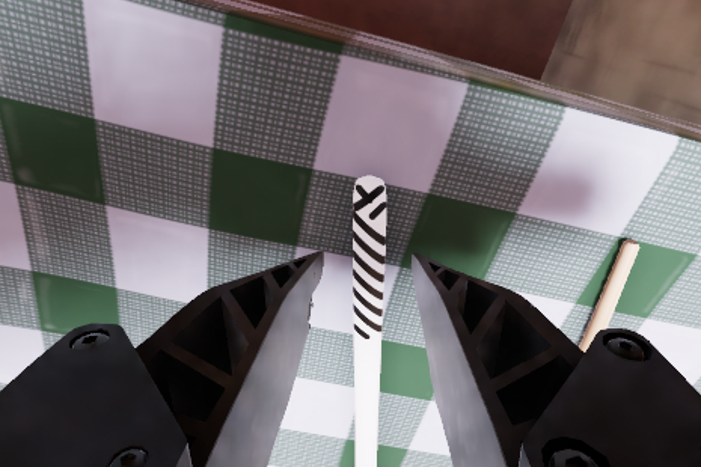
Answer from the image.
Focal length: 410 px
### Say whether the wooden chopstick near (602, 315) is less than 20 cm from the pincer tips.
Yes

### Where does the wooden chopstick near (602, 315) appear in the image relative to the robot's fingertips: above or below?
Below

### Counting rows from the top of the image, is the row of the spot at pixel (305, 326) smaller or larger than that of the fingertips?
Larger

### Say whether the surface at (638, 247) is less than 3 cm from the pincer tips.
No

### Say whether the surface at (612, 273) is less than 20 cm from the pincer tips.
Yes

